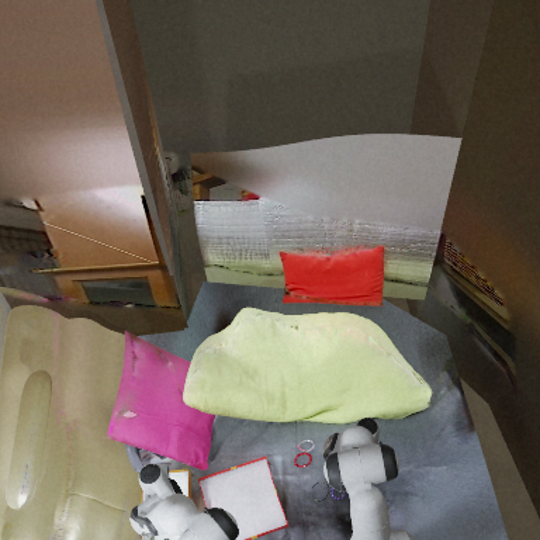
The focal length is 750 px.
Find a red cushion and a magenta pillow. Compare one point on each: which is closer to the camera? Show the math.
Red cushion: pixel (360, 273), depth ≈ 309.9 cm
Magenta pillow: pixel (149, 408), depth ≈ 276.3 cm
Comparison: 276.3 < 309.9
Answer: magenta pillow
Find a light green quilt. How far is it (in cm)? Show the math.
Location: (304, 370)
Edge pixels: (191, 361), (416, 372)
Span in the image = √((416 − 191)² + (372 − 361)²) = 225 px
Physical span ≈ 87.2 cm
Distance = focal length × physical span ÷ span in the image = 750 × 87.2 ÷ 225 = 290.7 cm
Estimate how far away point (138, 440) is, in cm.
274.1
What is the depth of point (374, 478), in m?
2.155
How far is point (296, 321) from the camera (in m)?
3.088
